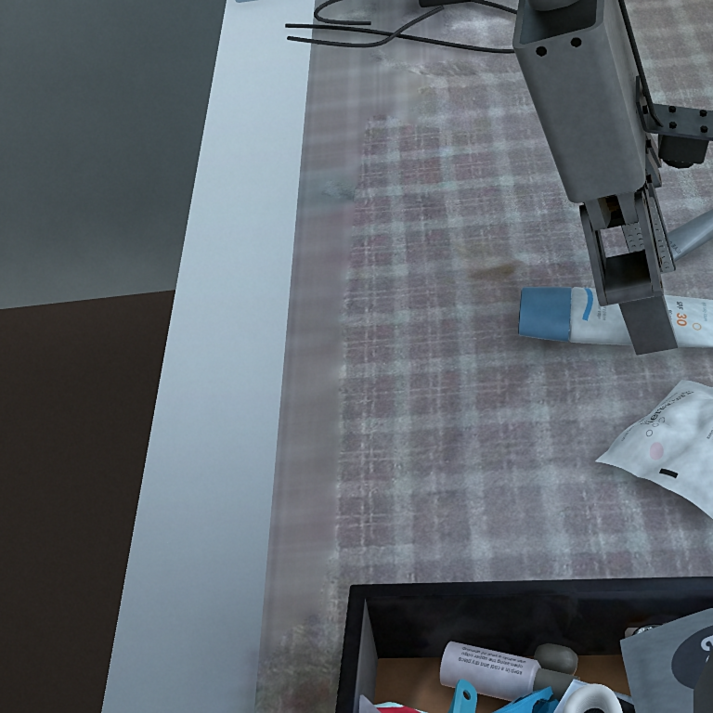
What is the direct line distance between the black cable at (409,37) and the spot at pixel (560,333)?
about 16.8 inches
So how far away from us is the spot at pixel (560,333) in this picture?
about 31.1 inches
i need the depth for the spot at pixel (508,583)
about 24.0 inches
